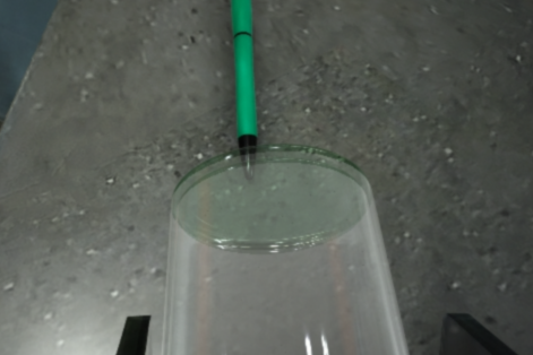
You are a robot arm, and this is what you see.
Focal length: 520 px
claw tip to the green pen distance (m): 0.118
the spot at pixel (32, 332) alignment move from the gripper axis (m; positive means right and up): [-0.097, -0.024]
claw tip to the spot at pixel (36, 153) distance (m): 0.156
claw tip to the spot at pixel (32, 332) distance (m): 0.110
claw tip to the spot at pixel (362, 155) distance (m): 0.126
